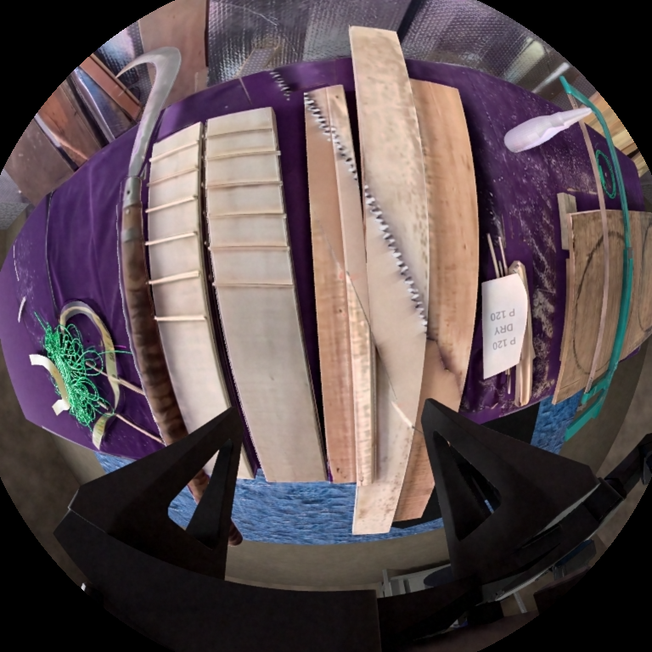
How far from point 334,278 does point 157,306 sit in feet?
0.567

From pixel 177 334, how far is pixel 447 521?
24.5cm

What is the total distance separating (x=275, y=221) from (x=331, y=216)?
46mm

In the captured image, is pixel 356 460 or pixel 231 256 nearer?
pixel 231 256

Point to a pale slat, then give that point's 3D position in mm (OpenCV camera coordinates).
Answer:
[238, 271], at (-74, -46, 197)

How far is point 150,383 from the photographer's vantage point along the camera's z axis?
202mm

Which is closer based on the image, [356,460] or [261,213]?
[261,213]

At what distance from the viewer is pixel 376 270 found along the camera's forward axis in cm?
19.6

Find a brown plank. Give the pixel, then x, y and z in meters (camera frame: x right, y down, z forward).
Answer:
[342,312], at (0.014, -0.011, 0.207)

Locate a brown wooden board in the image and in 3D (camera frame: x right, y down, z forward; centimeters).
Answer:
[586, 298], at (29.3, -3.1, 16.7)

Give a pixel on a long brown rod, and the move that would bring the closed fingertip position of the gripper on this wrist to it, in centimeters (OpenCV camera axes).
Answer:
[134, 314], offset (-18.5, -5.1, 8.4)

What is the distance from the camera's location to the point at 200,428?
0.249ft

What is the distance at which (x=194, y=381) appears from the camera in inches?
8.56

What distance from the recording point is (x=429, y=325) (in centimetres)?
21.5

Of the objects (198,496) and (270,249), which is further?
(198,496)

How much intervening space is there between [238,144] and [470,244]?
9.16 inches

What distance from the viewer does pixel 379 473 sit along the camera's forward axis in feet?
0.804

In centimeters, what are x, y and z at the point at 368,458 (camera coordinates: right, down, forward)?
(4.5, 14.0, 23.4)

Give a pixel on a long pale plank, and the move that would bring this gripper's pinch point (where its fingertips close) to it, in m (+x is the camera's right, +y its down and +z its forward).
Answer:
(383, 107), offset (0.050, -0.240, 0.057)

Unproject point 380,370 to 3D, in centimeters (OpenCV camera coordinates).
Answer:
(4.9, 4.0, 21.5)

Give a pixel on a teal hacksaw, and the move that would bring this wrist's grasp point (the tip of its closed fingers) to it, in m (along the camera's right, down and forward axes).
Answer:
(587, 393), offset (0.366, 0.056, 0.096)

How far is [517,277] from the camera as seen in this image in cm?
20.2

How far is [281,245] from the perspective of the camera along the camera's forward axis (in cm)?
19.3
